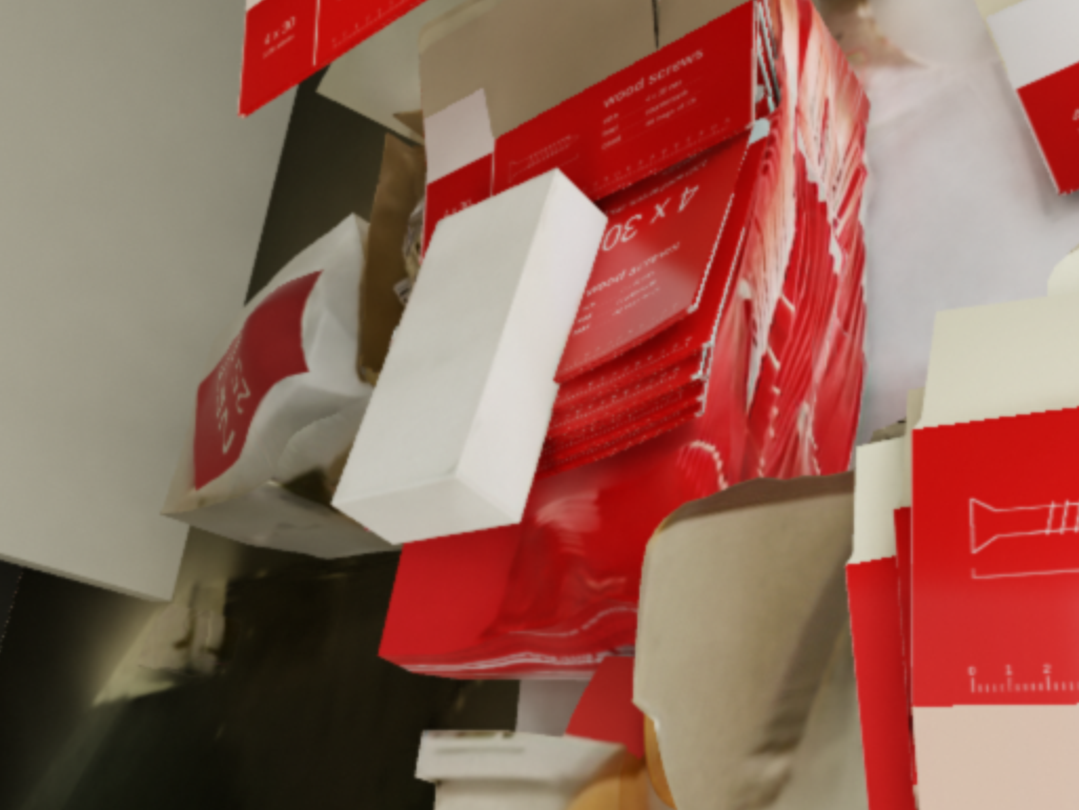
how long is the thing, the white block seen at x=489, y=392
259mm.
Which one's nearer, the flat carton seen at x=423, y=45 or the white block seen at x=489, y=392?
The white block.
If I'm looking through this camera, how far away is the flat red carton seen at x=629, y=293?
724mm.
